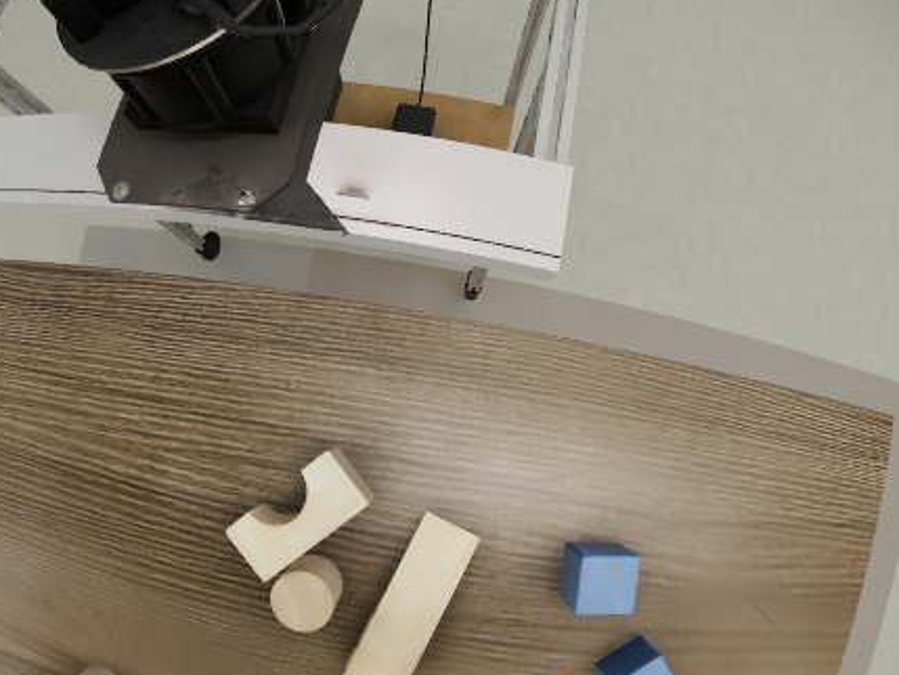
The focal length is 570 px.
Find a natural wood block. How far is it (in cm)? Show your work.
Position in the image: (430, 577)
Edges: (383, 592), (439, 620)
Apparent size = √((439 - 383)² + (620 - 592)²) = 63 px
True size ≈ 3.0 cm
Depth = focal length × true size / apparent size = 570 × 3.0 / 63 = 27.1 cm
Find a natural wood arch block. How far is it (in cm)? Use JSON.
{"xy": [265, 535], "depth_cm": 23.5}
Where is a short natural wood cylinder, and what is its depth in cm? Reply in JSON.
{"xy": [317, 594], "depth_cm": 23.7}
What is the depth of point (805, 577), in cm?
29.0
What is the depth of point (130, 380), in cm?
25.7
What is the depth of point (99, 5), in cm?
15.0
